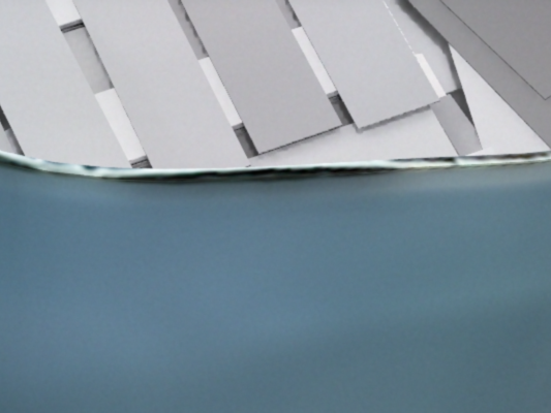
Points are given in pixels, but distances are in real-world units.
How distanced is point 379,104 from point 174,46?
0.088 metres

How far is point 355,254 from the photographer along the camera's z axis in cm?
70.5

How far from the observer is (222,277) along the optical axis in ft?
2.303

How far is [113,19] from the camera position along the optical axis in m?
0.895

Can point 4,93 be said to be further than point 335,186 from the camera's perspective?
Yes

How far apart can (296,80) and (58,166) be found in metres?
0.235

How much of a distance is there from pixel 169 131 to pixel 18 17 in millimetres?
86

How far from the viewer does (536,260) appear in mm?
739

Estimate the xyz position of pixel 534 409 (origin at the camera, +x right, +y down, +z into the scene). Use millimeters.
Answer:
(100, 78, 836)

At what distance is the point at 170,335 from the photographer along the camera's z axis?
2.383 ft

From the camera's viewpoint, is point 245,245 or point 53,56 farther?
point 53,56

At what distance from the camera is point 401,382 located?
0.780 metres

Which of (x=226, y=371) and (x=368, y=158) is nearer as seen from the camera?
(x=226, y=371)

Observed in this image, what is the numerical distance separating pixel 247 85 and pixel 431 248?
0.185m

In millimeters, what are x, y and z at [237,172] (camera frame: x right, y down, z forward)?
(-12, -10, 659)

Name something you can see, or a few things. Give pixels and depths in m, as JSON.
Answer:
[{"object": "grey metal strip", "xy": [242, 58], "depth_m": 0.884}]

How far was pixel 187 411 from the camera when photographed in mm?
766

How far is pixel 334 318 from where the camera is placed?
0.734 m
